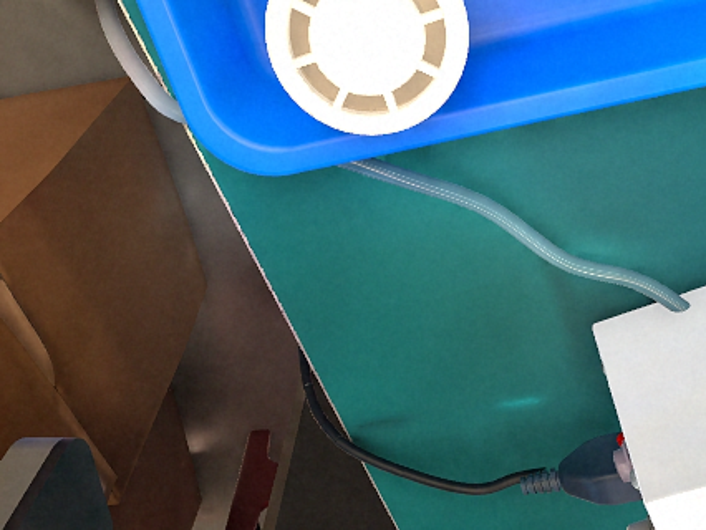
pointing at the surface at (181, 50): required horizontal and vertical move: Left 78 mm; up 14 mm.
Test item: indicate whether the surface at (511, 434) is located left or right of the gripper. Right.
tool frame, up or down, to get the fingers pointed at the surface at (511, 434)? Down.
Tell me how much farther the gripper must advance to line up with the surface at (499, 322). 197 mm.
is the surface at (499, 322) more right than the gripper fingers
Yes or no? Yes.
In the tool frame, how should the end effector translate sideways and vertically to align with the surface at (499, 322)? Right 33 mm; down 113 mm.
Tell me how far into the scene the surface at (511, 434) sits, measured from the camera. 363 mm.
